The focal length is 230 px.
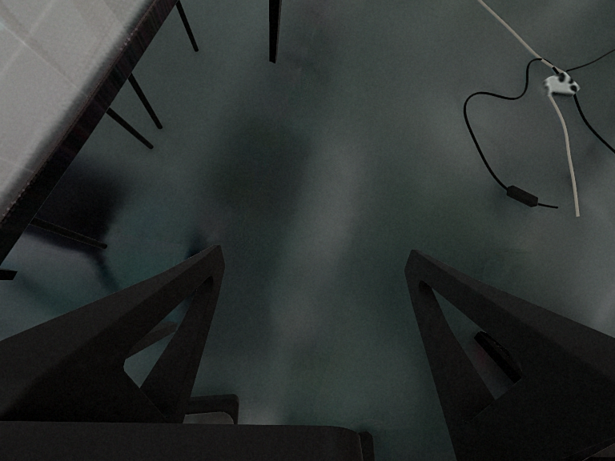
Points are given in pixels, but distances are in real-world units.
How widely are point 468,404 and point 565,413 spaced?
0.040m

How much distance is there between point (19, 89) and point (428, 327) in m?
0.205

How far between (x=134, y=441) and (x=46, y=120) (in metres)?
0.142

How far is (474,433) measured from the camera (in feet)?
0.234

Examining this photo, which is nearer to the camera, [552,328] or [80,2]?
[552,328]

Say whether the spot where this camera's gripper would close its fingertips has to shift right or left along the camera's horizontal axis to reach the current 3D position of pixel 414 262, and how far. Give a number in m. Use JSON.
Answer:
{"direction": "right", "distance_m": 0.045}

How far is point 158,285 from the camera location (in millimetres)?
69

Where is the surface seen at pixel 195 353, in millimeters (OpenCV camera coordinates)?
(-43, 47, 89)

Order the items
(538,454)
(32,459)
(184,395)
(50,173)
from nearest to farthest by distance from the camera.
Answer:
1. (32,459)
2. (538,454)
3. (184,395)
4. (50,173)

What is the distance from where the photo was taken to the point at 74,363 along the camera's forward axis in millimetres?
43

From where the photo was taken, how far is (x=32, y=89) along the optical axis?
0.106m

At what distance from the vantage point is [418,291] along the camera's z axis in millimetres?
103

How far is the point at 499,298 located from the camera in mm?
67

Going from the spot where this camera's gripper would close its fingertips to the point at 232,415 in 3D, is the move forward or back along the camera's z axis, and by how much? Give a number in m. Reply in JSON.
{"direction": "forward", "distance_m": 0.511}

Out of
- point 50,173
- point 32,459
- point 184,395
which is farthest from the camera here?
point 50,173

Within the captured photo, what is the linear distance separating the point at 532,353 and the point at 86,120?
0.187m

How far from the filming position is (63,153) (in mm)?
108

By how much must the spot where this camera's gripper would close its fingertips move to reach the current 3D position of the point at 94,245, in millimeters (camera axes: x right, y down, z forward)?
(-621, 30, 568)

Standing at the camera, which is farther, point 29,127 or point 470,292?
point 29,127

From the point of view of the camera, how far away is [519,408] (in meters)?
0.057

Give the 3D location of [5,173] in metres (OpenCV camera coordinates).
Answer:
(-0.126, -0.024, 0.098)

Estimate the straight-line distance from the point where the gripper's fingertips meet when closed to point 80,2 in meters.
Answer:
0.174

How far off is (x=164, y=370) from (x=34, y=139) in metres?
0.114

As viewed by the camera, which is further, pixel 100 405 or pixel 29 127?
pixel 29 127

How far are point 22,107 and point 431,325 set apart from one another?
198mm

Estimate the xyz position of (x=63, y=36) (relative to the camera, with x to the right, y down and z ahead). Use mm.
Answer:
(-117, -94, 113)

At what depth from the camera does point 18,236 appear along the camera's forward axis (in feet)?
0.339
